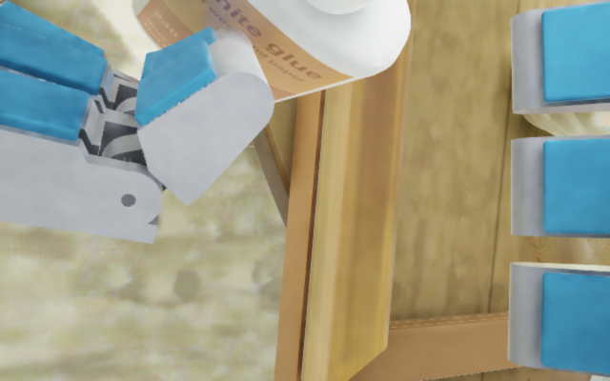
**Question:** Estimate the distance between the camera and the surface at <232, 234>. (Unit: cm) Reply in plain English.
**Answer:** It's about 115.5 cm away.

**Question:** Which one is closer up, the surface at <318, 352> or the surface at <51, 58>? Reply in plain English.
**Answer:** The nearer one is the surface at <51, 58>.

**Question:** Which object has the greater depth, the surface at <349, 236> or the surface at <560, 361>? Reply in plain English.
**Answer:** Probably the surface at <349, 236>.

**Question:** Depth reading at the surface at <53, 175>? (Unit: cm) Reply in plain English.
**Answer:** Roughly 11.6 cm.

